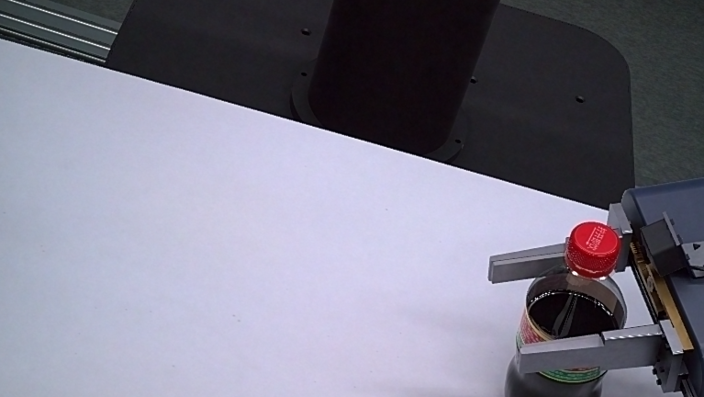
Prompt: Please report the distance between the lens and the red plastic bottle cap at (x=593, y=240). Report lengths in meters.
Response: 0.886 metres

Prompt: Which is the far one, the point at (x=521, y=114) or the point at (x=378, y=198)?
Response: The point at (x=521, y=114)

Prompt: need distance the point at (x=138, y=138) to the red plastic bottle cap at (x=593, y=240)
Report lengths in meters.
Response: 0.373 metres

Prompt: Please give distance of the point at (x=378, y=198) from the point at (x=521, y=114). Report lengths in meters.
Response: 0.614 metres

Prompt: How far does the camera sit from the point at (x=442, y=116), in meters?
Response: 1.560 metres

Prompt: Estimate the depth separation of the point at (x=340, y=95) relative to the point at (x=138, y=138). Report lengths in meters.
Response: 0.442 metres

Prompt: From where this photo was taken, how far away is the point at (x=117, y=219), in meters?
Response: 1.038 metres

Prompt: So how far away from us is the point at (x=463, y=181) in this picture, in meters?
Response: 1.160 metres

